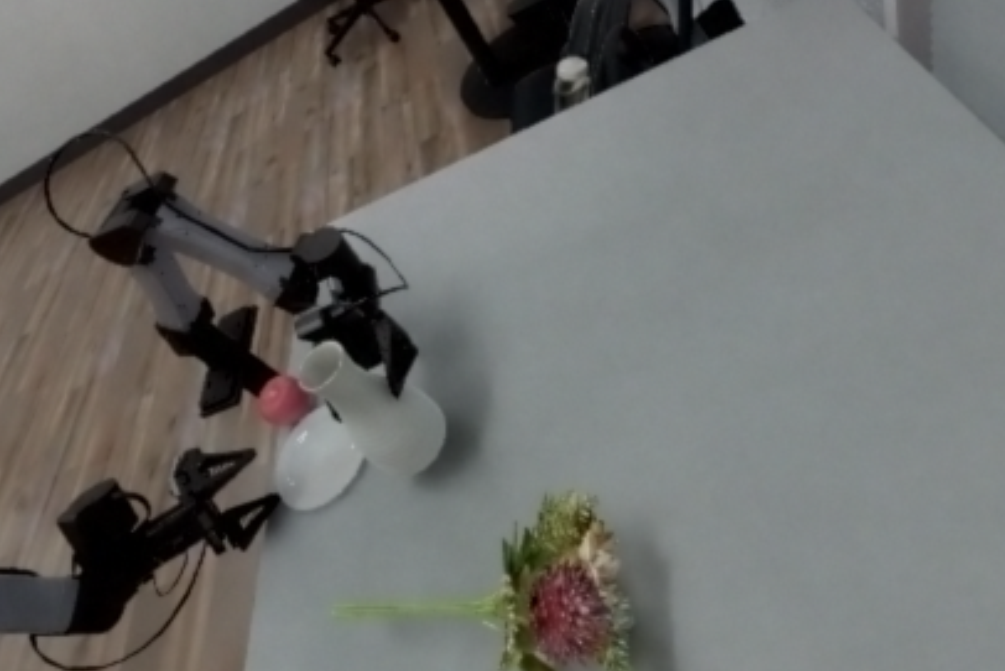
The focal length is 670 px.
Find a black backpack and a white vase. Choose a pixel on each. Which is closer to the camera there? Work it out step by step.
Black backpack: at (627, 55), depth ≈ 138.5 cm
White vase: at (399, 432), depth ≈ 76.0 cm
Depths: 76.0 < 138.5
Closer: white vase
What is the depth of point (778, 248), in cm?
80.8
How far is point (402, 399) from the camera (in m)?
0.77
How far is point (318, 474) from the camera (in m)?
0.94
